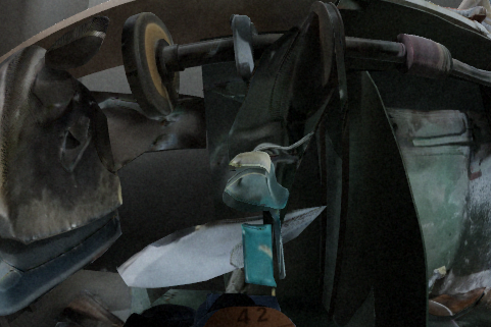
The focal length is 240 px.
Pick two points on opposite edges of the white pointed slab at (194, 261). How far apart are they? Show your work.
Actual span ≈ 13.0 cm
Edges: (185, 228), (200, 281)
Span in the image = √((200 - 185)² + (281 - 228)²) = 55 px
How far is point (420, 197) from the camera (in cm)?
45.9
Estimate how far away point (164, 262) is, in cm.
57.3
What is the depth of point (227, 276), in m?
0.585
